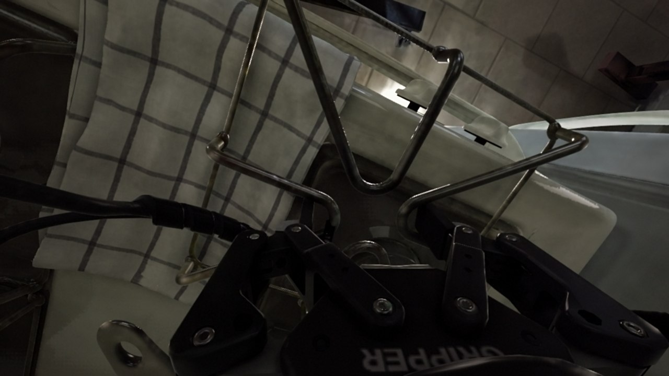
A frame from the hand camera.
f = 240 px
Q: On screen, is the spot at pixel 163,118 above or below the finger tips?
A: The spot at pixel 163,118 appears above the finger tips in the photo.
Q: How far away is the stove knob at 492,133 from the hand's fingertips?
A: Around 17.9 centimetres to the stove knob at 492,133.
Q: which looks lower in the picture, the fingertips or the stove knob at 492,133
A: In the picture, the fingertips appear lower than the stove knob at 492,133.
